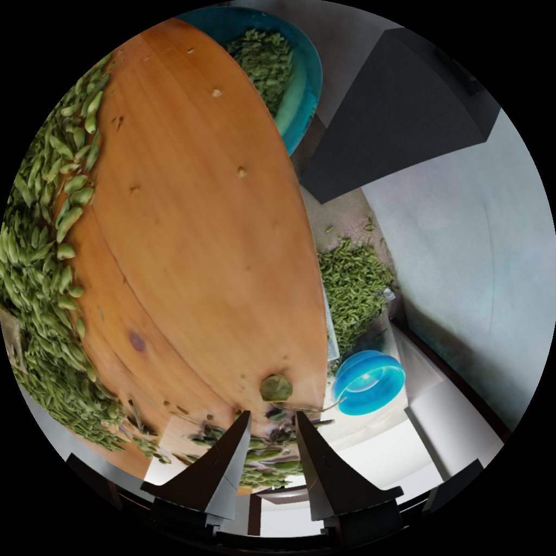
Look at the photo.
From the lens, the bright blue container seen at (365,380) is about 0.941 m away.
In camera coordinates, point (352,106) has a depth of 0.187 m.
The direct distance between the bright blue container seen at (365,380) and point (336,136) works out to 1.154 m.
